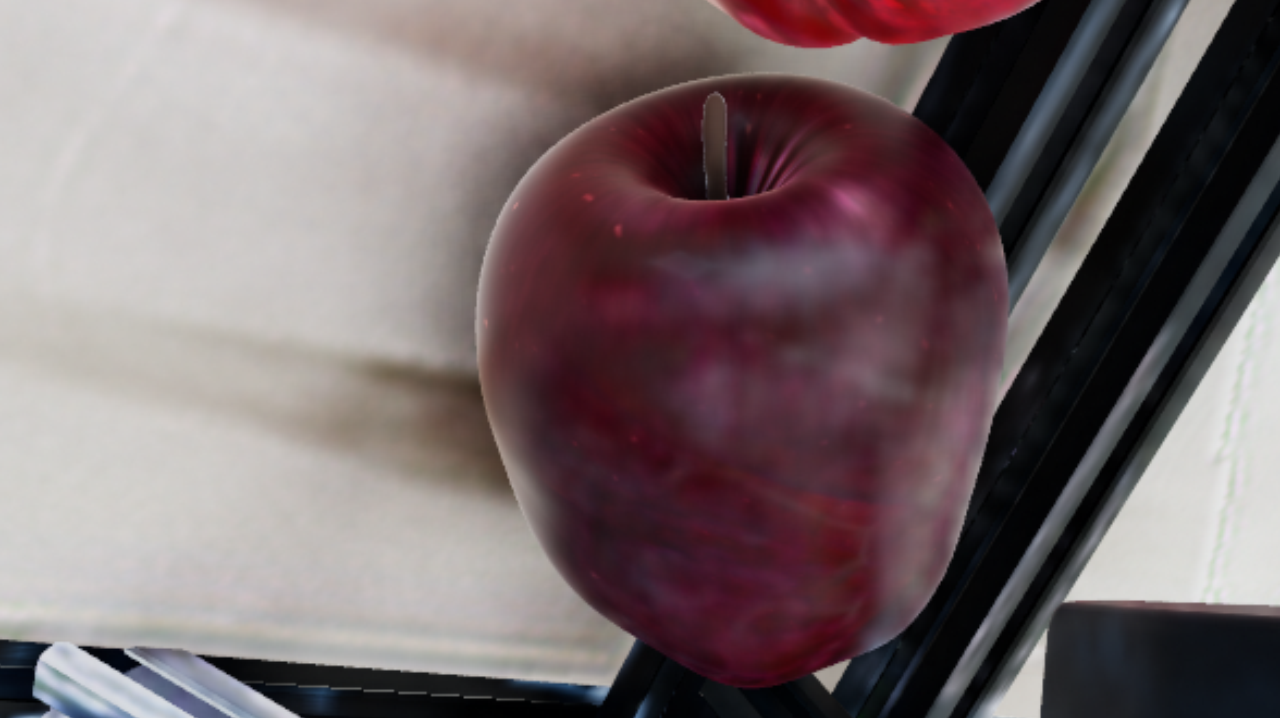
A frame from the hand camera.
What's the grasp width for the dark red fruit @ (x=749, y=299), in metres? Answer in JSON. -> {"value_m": 0.064}
